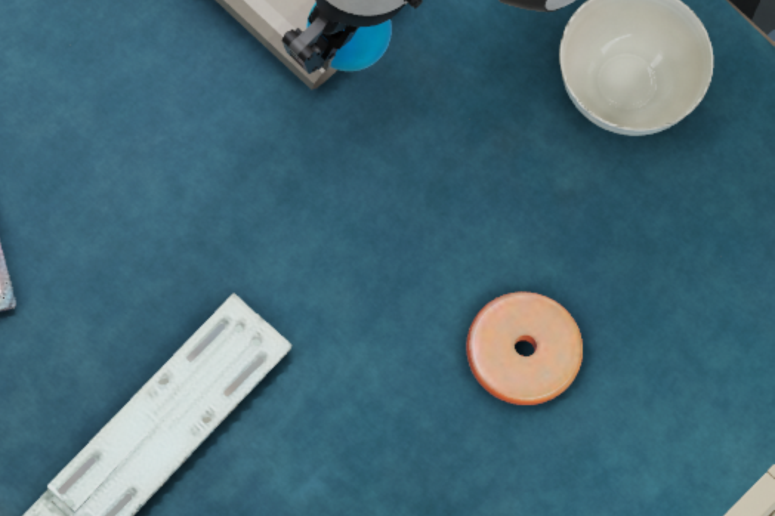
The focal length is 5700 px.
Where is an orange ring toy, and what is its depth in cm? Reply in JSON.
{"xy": [562, 333], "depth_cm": 433.9}
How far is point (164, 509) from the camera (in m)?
4.30
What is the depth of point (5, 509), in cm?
429.7
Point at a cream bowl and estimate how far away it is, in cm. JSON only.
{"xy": [621, 73], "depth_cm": 441.8}
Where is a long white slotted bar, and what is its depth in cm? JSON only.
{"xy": [114, 498], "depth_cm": 428.4}
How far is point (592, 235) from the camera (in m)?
4.38
